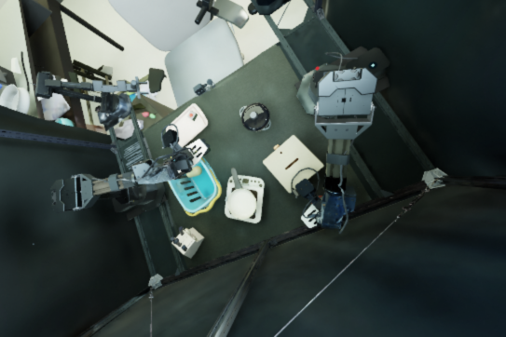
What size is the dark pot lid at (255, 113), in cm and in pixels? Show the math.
Physical size ≈ 11.8 cm
Opposite edges: (255, 102), (255, 131)
Apparent size = 131 − 102 = 29 px
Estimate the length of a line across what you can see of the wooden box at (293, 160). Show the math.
Physical size ≈ 14.6 cm
Opposite edges: (275, 176), (308, 149)
Apparent size = √((308 − 275)² + (176 − 149)²) = 43 px
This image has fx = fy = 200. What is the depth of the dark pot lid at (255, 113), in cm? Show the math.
Distance from the camera = focal length × physical size ÷ apparent size = 200 × 11.8 ÷ 29 = 81.4 cm
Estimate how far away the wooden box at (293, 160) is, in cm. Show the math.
Distance from the camera = focal length × physical size ÷ apparent size = 200 × 14.6 ÷ 43 = 67.9 cm
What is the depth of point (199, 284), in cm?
69.3
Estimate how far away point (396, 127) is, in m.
0.660
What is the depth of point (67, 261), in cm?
71.2
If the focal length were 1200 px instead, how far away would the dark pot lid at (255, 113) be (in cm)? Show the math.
Distance from the camera = focal length × physical size ÷ apparent size = 1200 × 11.8 ÷ 29 = 488.3 cm
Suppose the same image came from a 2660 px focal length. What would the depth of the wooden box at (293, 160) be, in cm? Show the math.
Distance from the camera = focal length × physical size ÷ apparent size = 2660 × 14.6 ÷ 43 = 903.2 cm
